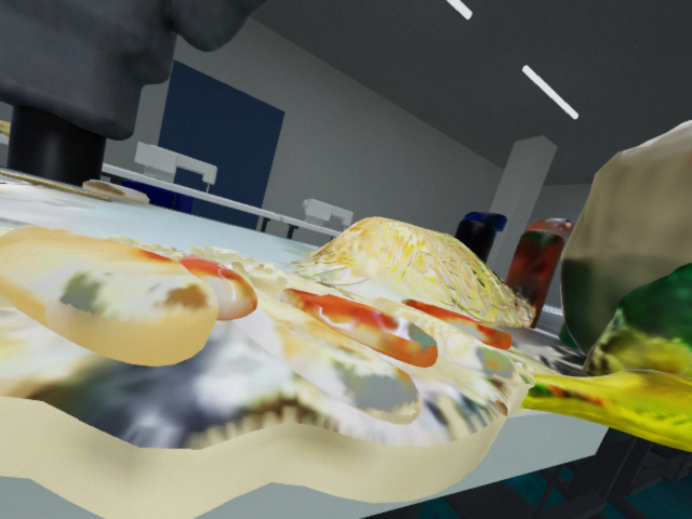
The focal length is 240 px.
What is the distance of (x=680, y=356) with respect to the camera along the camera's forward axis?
164 mm

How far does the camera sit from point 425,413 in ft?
0.209

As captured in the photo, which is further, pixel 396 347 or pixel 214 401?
pixel 396 347

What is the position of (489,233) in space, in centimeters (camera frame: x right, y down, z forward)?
(25.7, -4.7, 42.8)

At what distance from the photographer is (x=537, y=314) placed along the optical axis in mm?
333

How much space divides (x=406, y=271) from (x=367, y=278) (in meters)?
0.042

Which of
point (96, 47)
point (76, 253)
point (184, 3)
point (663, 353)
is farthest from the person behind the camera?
point (184, 3)

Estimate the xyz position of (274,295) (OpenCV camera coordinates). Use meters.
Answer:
(-0.034, 0.017, 0.113)

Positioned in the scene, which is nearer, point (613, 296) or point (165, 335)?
point (165, 335)

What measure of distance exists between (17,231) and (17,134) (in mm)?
693

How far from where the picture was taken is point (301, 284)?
0.144 m

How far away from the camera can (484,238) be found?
42.7 cm

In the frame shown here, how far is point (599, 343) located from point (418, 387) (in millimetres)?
238

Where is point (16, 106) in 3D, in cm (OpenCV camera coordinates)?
(-62.0, -28.8, 45.0)

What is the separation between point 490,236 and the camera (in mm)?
430

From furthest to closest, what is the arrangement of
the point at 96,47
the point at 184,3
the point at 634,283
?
the point at 184,3 → the point at 96,47 → the point at 634,283

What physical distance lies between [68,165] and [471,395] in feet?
2.558

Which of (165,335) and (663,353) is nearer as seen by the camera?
(165,335)

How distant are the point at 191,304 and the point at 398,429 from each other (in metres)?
0.057

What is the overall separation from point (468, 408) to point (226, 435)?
6.6 centimetres

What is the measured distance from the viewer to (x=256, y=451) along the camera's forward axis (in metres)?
0.048

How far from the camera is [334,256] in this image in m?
0.267

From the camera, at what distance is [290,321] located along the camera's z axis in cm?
7.9
